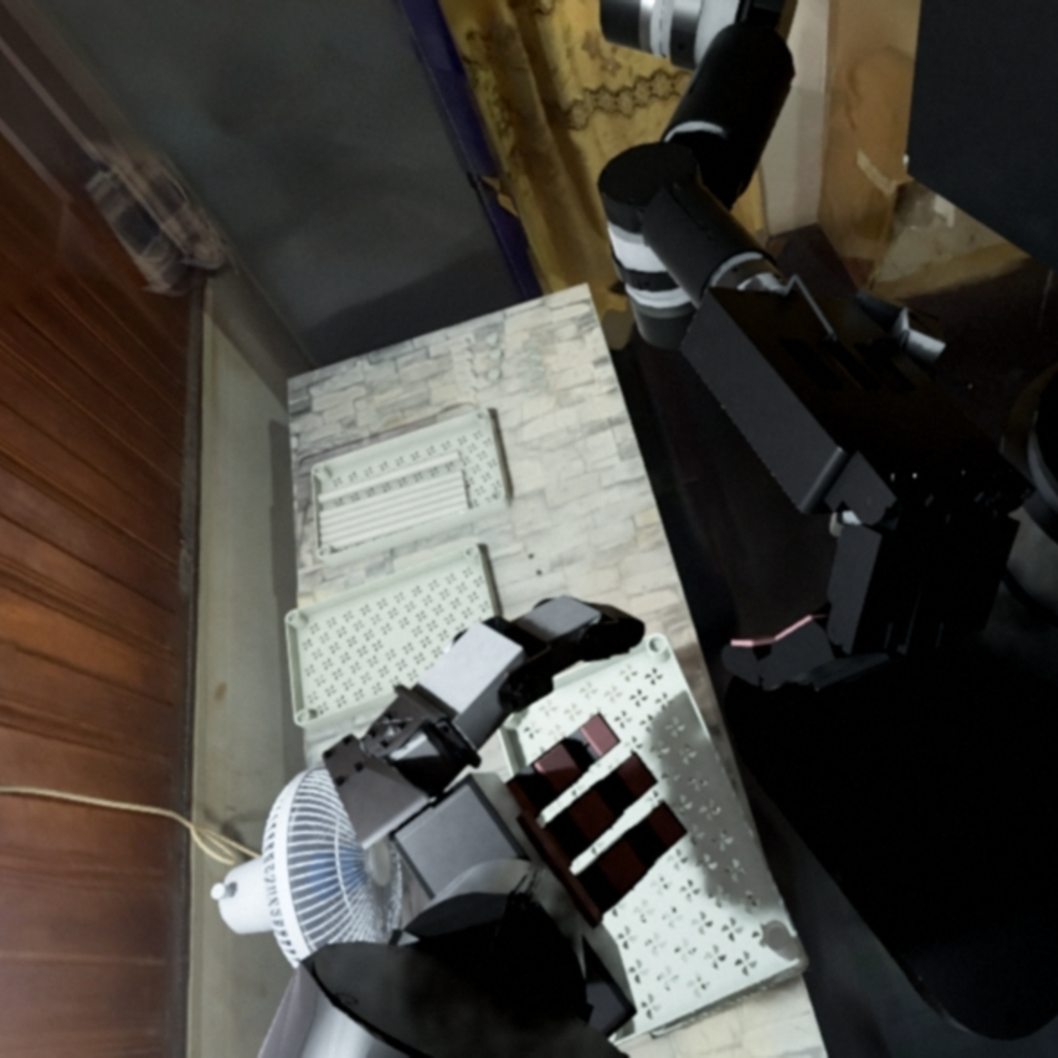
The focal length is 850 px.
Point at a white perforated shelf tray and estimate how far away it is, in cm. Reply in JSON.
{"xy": [393, 584], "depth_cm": 109.7}
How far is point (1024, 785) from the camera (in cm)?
93.6
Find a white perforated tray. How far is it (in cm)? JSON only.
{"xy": [441, 431], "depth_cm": 119.5}
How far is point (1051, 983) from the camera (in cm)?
95.1
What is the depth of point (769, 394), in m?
0.40
